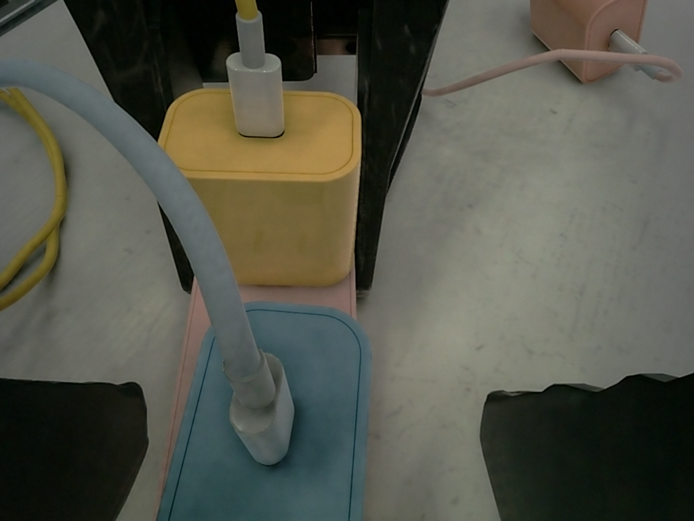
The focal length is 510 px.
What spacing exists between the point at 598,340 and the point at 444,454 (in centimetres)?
6.3

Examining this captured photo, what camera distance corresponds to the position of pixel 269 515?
0.226 ft

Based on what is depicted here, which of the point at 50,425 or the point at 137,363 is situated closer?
the point at 50,425

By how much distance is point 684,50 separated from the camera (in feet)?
0.822

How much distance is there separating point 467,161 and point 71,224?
0.150 m

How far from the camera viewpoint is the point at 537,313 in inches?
6.57

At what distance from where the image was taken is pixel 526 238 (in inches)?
7.23

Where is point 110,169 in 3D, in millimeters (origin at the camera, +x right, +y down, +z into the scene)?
(-91, -35, 196)

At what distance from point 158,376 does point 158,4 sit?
101 millimetres

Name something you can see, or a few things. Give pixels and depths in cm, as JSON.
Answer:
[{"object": "blue charging cable", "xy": [192, 211], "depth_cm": 4.8}, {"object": "pink charging cable", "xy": [613, 58], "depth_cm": 16.2}, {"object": "yellow charging cable", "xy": [5, 302], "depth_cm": 14.5}]

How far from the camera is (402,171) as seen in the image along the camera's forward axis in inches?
7.88

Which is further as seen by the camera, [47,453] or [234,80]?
[234,80]

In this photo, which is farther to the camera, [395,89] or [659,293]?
[659,293]

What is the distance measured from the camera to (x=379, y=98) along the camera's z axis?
12.8 centimetres

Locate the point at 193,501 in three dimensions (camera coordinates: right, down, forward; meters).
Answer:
(-0.021, 0.033, 0.070)

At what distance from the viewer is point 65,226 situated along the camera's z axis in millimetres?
181

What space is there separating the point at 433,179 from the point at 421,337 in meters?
0.068

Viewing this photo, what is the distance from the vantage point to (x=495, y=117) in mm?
219
